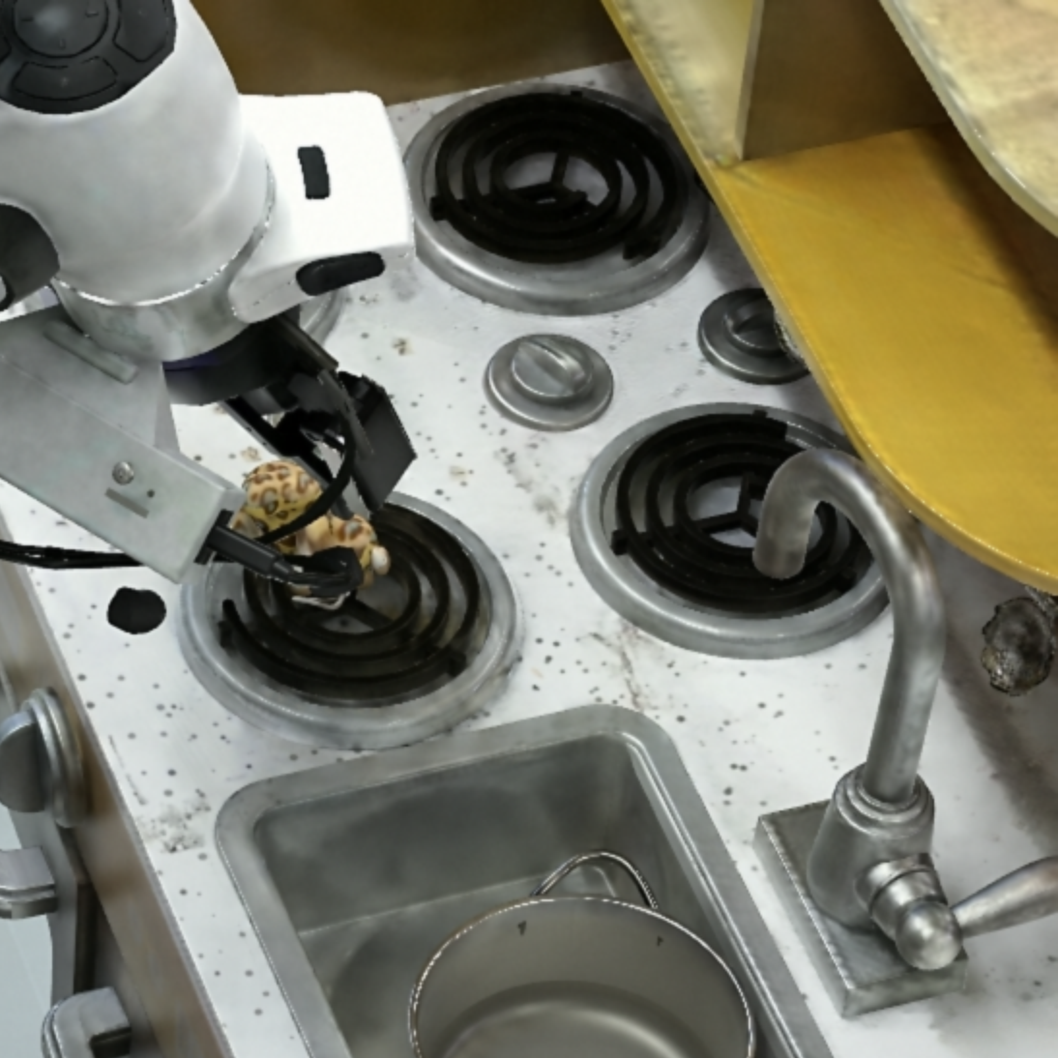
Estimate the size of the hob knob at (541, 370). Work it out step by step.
True size: about 3.5 cm
Edges: (510, 363), (593, 382)
Size in pixels = sqrt((593 - 510)^2 + (382 - 363)^2) = 85 px
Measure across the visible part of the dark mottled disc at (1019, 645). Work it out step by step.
True size: about 3.7 cm
Edges: (1019, 598), (1019, 695)
Size in pixels = 695 - 598 = 97 px
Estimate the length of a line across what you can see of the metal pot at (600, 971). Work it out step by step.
True size: about 12.2 cm
Edges: (415, 981), (740, 981)
Size in pixels = 740 - 415 = 325 px
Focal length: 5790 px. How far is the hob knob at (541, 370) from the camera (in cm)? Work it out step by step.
Depth = focal length * true size / size in pixels = 5790 * 3.5 / 85 = 238.4 cm
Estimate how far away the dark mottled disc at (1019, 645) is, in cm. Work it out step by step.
Depth = focal length * true size / size in pixels = 5790 * 3.7 / 97 = 220.9 cm
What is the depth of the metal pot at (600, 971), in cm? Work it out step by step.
Depth = focal length * true size / size in pixels = 5790 * 12.2 / 325 = 217.3 cm
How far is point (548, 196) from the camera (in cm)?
244.7
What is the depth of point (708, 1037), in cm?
220.5
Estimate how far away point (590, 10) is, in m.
2.492
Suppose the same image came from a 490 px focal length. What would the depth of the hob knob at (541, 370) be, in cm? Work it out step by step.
Depth = focal length * true size / size in pixels = 490 * 3.5 / 85 = 20.2 cm
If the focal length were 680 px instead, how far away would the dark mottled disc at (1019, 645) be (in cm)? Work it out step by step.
Depth = focal length * true size / size in pixels = 680 * 3.7 / 97 = 25.9 cm
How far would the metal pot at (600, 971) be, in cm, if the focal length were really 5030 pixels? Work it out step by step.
Depth = focal length * true size / size in pixels = 5030 * 12.2 / 325 = 188.8 cm
